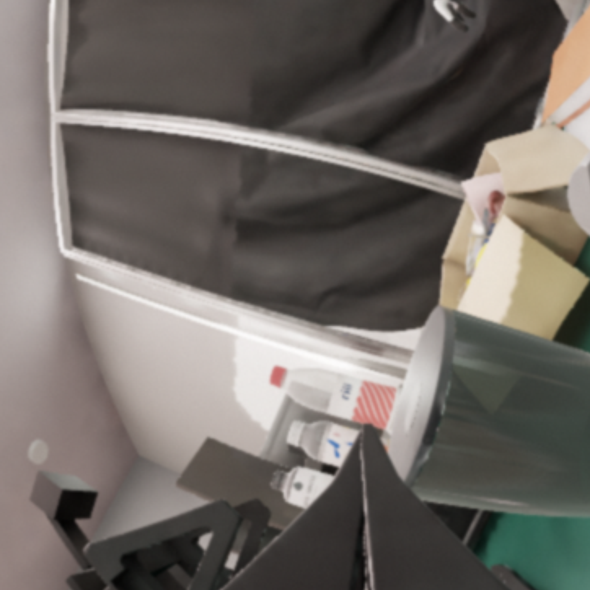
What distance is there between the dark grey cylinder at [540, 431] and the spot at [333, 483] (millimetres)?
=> Roughly 151 mm
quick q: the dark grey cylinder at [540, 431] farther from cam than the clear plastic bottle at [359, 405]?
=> No
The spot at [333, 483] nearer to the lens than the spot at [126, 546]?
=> Yes
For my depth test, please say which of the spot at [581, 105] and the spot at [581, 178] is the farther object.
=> The spot at [581, 105]
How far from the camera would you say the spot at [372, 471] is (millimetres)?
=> Roughly 75 mm
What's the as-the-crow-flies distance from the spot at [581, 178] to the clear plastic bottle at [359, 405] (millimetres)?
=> Roughly 452 mm
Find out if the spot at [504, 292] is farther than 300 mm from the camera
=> Yes
